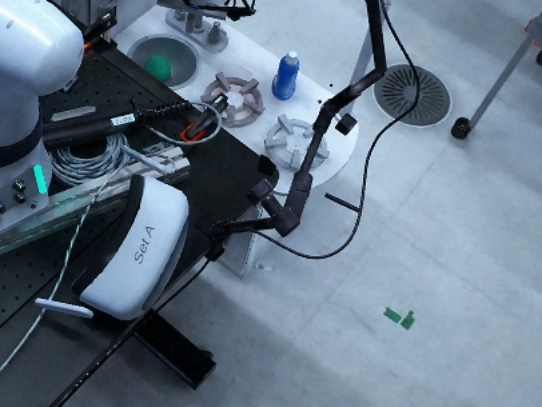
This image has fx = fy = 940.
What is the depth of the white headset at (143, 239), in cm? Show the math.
Real size ≈ 19.6 cm
Edge pixels: (104, 311), (172, 187)
Size in pixels = √((172 - 104)² + (311 - 187)²) = 141 px
Depth = focal length · real size / size in pixels = 940 · 19.6 / 141 = 130.7 cm
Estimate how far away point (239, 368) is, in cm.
212.4
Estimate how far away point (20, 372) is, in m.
1.285
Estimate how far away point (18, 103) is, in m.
1.185
